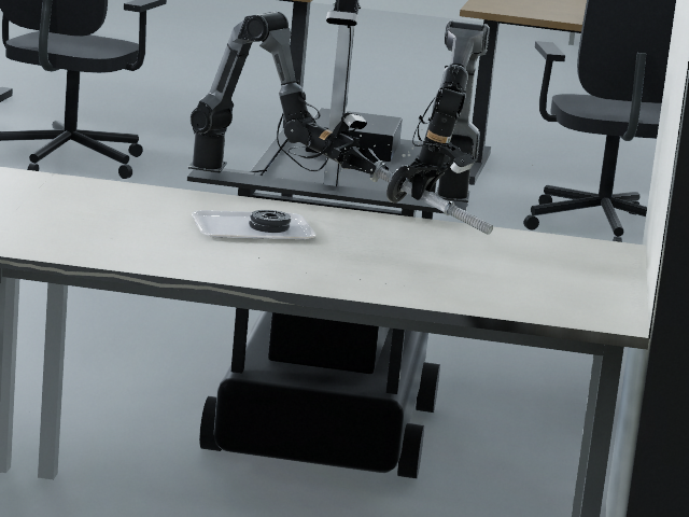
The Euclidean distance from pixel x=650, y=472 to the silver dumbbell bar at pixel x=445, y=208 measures 0.78 m.
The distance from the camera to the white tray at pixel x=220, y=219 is 4.44 m.
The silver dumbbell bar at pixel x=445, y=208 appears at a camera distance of 4.34 m.
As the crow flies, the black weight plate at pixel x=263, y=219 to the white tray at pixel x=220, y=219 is 0.13 m.
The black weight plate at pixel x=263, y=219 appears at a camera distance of 4.37 m.
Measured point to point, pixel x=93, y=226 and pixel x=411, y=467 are 1.16 m apart.
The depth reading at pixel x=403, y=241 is 4.42 m.
